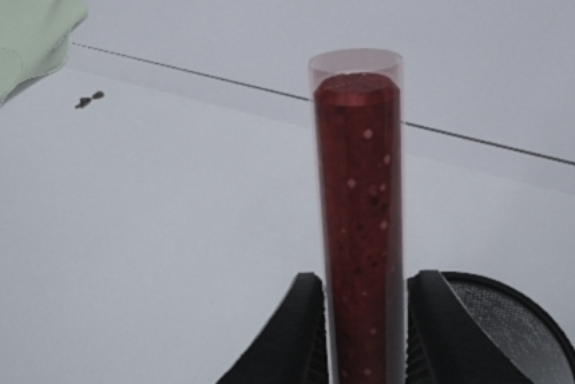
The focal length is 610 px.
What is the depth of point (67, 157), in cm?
45.8
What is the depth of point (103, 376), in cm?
33.5
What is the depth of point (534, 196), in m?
0.380
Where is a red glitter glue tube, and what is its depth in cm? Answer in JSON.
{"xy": [359, 300], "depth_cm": 9.8}
